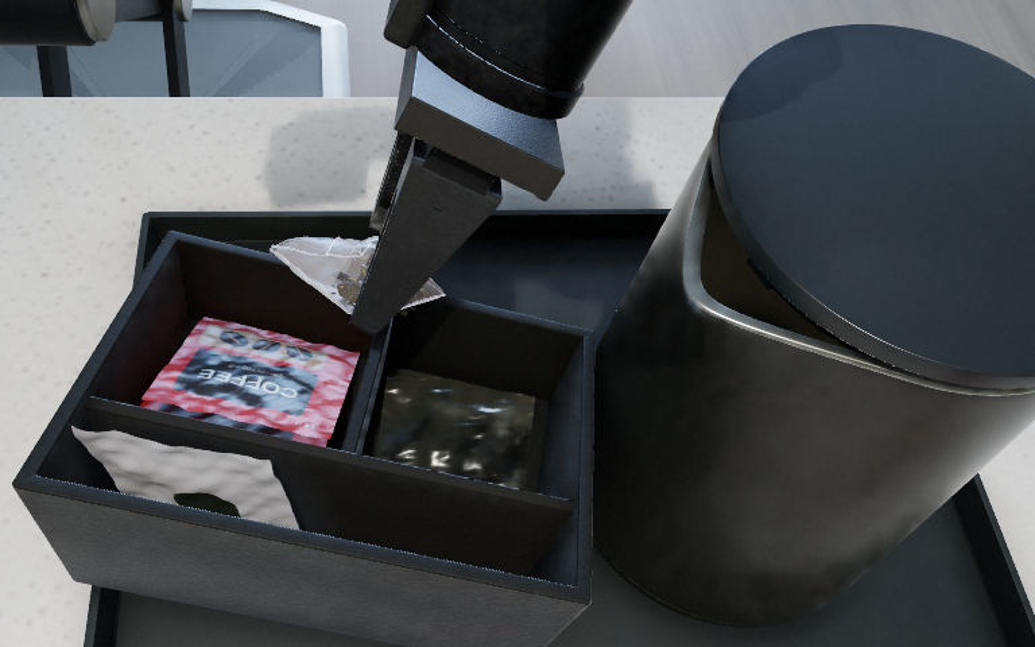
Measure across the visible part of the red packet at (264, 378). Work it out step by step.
Actual span ≈ 6.4 cm
Edges: (172, 357), (344, 397)
Apparent span = sqrt((344 - 172)^2 + (397 - 357)^2) = 177 px
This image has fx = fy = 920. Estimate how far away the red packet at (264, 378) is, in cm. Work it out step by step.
Depth = focal length * actual span / apparent span = 920 * 6.4 / 177 = 33.3 cm
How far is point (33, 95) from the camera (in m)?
1.23
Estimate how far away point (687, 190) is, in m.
0.26
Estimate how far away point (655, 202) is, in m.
0.47
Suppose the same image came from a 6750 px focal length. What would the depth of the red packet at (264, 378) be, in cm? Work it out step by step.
Depth = focal length * actual span / apparent span = 6750 * 6.4 / 177 = 244.1 cm
